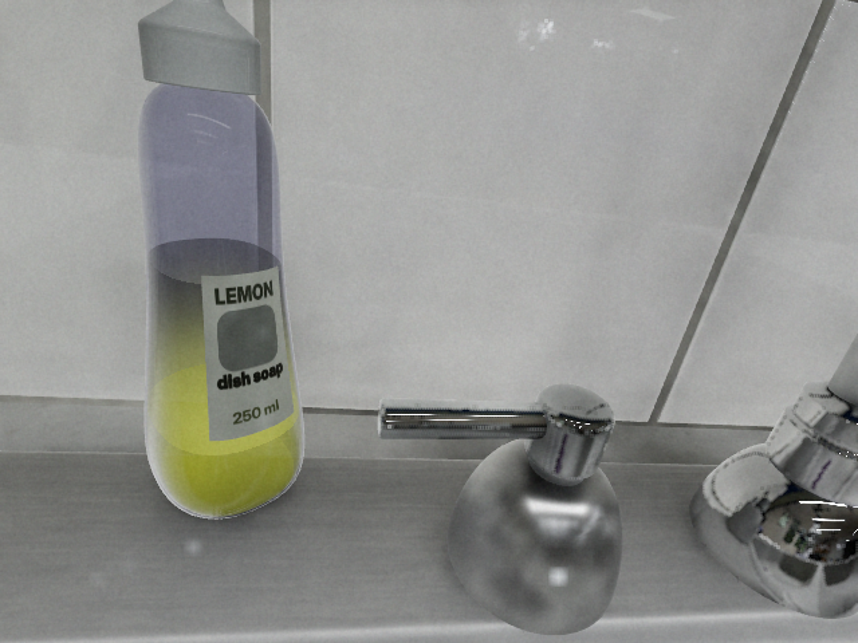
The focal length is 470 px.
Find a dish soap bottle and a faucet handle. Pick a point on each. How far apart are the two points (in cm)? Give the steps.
Dish soap bottle: pixel (205, 261), depth ≈ 12.6 cm
Faucet handle: pixel (567, 425), depth ≈ 13.1 cm
Difference across the image ≈ 10.9 cm
Depth difference = 13.1 - 12.6 = 0.5 cm
Total distance = √(difference across the image² + depth difference²) = √(10.9² + 0.5²) = 10.9 cm
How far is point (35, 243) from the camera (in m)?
0.177
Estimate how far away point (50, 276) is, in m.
0.184
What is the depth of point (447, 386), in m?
0.229
